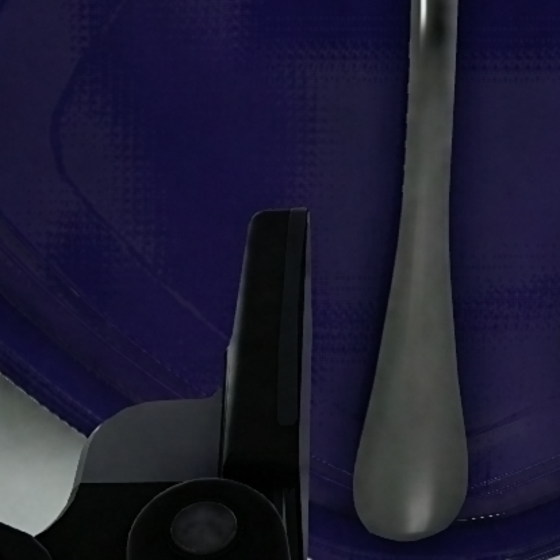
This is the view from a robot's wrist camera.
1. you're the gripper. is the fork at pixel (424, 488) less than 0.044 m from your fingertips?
nope
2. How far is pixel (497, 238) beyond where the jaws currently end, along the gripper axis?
Moving straight along its axis, the tool tip reaches the level of pixel (497, 238) after 4.6 cm.
